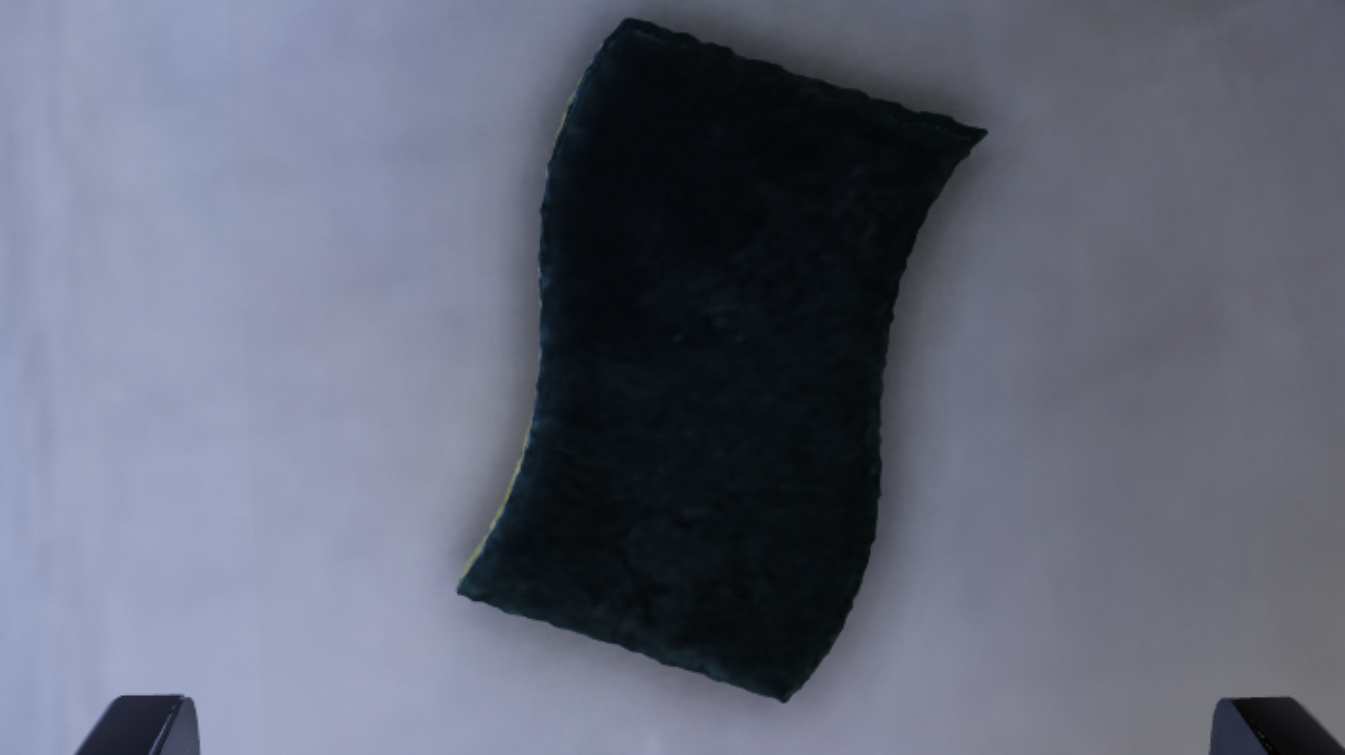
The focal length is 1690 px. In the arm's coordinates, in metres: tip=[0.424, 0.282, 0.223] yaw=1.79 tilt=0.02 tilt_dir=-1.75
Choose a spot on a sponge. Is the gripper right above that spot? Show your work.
Sponge: at (813, 202)
Spot straight below the gripper: (666, 365)
Offset right in the picture ≈ 0.026 m
Offset up in the picture ≈ 0.030 m
Picture right, in the arm's axes = (cos(yaw), sin(yaw)) = (cos(1.79), sin(1.79)) = (-0.217, 0.976)
Picture up, in the arm's axes = (-sin(yaw), cos(yaw)) = (-0.976, -0.217)
Move = offset right × picture right + offset up × picture up = 0.026 × (-0.217, 0.976) + 0.030 × (-0.976, -0.217) = (-0.035, 0.019) m
Target = tip + move = (0.424, 0.282) + (-0.035, 0.019) = (0.389, 0.301) m
Length of the move = √((-0.035)² + 0.019²) = 0.040 m
Lined up (within 0.02 m)? 0.040 ≥ 0.02, so no
